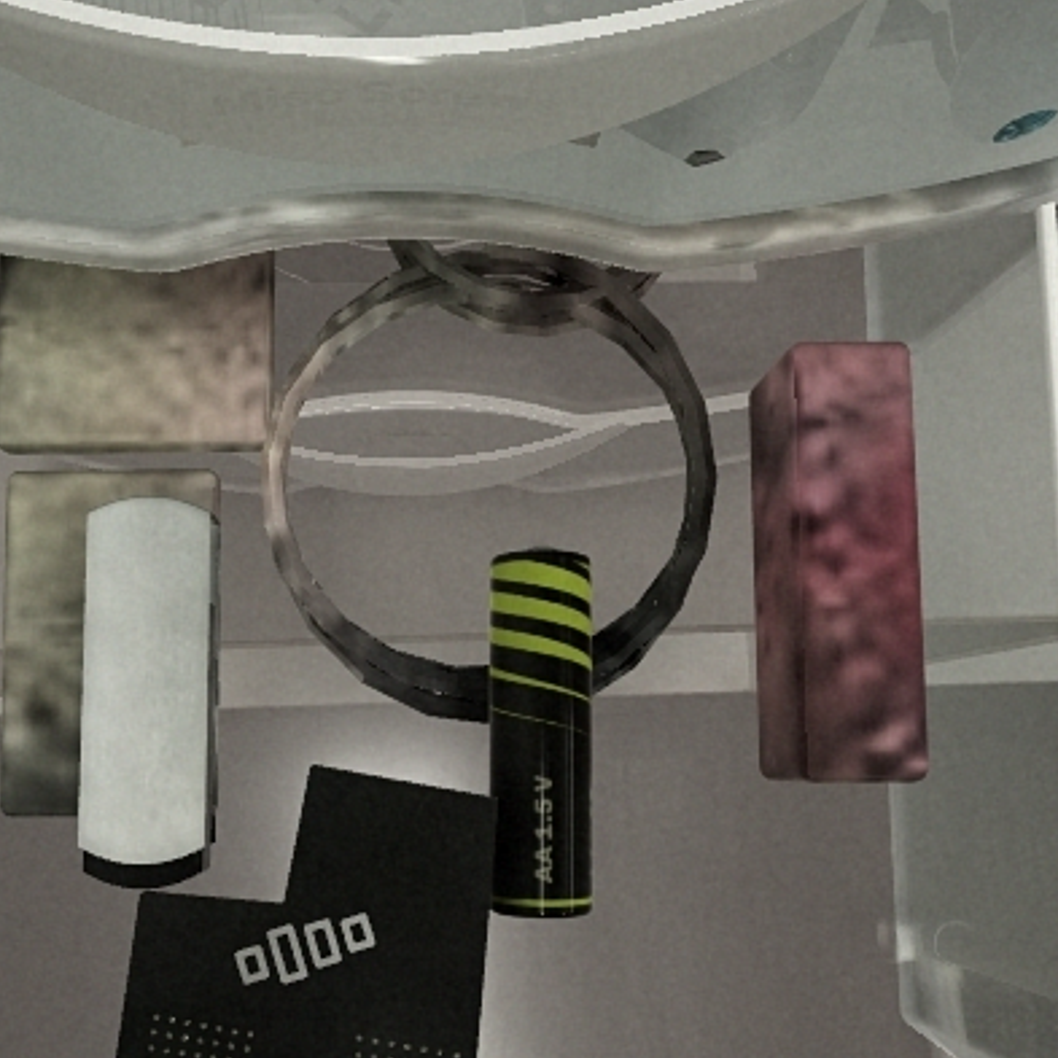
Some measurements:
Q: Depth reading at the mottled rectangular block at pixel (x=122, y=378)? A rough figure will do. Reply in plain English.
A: Close to 17 centimeters.
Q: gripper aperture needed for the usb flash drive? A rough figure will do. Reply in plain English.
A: About 2 centimeters, judging by the image.
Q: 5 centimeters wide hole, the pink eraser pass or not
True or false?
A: true
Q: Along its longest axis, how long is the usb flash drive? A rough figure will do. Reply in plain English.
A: I'd guess 5 centimeters.
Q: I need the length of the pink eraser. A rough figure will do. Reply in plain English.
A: Maybe 6 centimeters.
